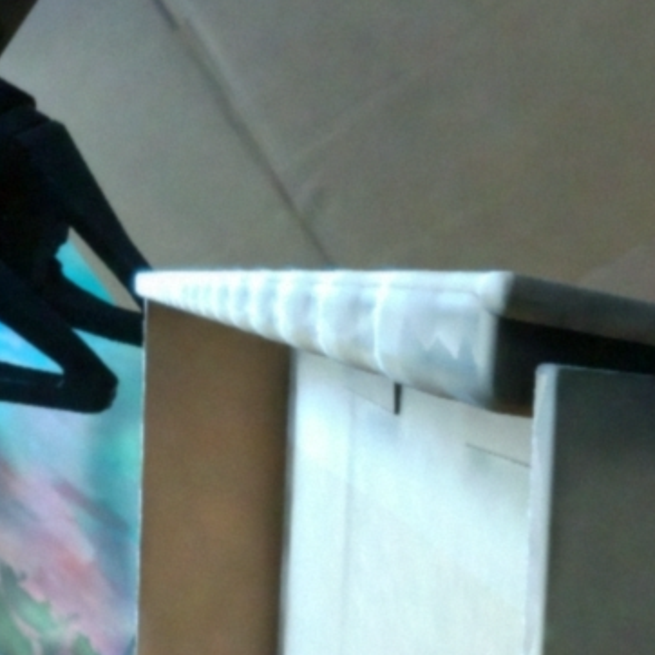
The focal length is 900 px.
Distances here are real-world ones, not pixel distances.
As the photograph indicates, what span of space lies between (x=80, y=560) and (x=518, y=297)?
1.07 m

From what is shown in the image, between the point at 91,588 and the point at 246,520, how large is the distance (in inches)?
34.97

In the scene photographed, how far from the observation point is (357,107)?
2.551 feet

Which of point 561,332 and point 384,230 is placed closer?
point 561,332

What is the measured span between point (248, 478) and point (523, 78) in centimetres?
59.7

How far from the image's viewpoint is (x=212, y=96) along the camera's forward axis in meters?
0.80

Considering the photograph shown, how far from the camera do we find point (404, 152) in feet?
2.56

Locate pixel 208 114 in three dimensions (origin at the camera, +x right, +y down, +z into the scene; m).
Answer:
(-0.101, -0.180, 0.803)

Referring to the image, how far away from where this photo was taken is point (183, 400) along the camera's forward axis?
0.732 ft

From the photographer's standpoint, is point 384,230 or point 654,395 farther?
point 384,230

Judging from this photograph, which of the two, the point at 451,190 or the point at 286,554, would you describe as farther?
the point at 451,190

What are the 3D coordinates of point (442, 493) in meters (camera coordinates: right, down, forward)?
(0.017, 0.025, 0.132)

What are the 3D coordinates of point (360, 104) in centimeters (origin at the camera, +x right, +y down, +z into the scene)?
(2.9, -18.6, 77.6)

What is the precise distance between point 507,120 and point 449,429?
0.67 metres

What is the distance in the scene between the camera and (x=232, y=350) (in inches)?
8.86

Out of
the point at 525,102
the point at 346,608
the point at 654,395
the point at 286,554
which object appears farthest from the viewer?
the point at 525,102

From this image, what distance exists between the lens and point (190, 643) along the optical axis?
0.23 m

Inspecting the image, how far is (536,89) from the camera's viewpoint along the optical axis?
745 millimetres

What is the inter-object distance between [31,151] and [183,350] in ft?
0.35

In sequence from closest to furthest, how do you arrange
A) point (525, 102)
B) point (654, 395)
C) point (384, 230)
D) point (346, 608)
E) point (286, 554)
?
1. point (654, 395)
2. point (346, 608)
3. point (286, 554)
4. point (525, 102)
5. point (384, 230)

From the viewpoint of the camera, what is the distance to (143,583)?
8.80 inches

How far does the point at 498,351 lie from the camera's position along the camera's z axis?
34 mm
